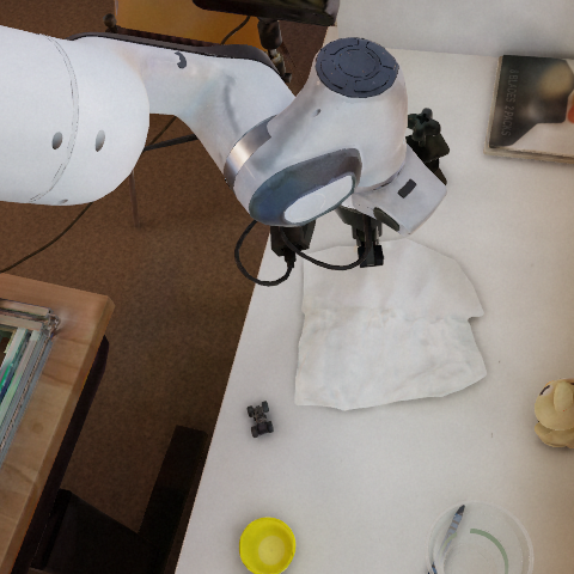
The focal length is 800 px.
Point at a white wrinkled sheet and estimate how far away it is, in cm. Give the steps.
Position in the image: (411, 344)
Endpoints: (301, 334), (482, 308)
Apparent size = √((482 - 301)² + (334 - 308)²) = 183 px
Actual size ≈ 21.5 cm
Depth = focal length × actual size / apparent size = 800 × 21.5 / 183 = 94.0 cm
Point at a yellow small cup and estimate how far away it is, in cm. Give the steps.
Position in the image: (275, 544)
Endpoints: (239, 545), (295, 545)
Apparent size = 295 - 239 = 56 px
Actual size ≈ 5.9 cm
Depth = focal length × actual size / apparent size = 800 × 5.9 / 56 = 84.3 cm
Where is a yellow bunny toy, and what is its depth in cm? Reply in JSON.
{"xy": [556, 396], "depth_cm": 76.0}
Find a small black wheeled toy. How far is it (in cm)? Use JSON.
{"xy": [264, 426], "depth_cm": 90.2}
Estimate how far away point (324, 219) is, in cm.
103.4
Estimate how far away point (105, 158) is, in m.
0.518
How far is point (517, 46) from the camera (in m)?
1.095
